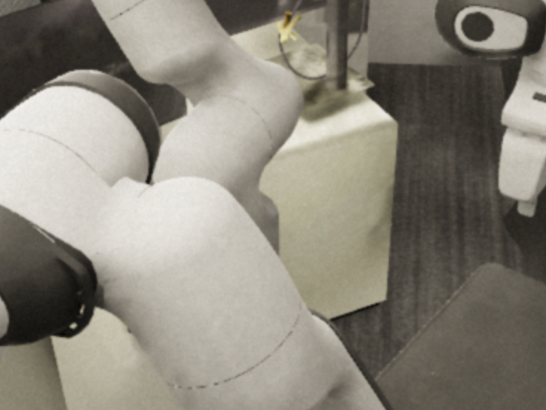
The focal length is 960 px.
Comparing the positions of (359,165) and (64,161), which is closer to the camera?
(64,161)

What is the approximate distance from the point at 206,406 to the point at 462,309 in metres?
0.849

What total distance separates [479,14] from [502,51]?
0.044 meters

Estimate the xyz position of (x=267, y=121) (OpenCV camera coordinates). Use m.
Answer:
(-0.006, -0.098, 1.136)

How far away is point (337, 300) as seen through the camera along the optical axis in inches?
94.81

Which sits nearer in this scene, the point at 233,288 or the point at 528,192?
the point at 233,288

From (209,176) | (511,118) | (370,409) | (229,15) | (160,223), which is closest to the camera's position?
(160,223)

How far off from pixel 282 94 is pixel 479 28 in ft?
0.898

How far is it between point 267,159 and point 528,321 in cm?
48.3

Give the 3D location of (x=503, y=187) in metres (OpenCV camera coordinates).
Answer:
(0.239, -0.018, 1.028)

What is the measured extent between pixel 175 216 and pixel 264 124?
1.863 feet

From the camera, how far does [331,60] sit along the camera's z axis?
7.273 feet

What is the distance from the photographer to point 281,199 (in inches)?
84.37

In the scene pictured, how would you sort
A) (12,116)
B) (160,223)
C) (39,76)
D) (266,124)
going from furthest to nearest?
(39,76)
(266,124)
(12,116)
(160,223)

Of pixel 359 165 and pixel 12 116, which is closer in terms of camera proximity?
pixel 12 116

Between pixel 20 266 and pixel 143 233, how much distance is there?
7.7 cm

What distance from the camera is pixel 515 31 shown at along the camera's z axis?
96.7 cm

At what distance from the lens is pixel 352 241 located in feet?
7.593

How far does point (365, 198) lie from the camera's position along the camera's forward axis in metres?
2.255

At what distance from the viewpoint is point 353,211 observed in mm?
2262

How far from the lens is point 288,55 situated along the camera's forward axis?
2.420 m

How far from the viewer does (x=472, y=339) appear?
1355 millimetres

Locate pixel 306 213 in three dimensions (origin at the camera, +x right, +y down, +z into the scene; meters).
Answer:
(0.075, 0.019, 2.199)
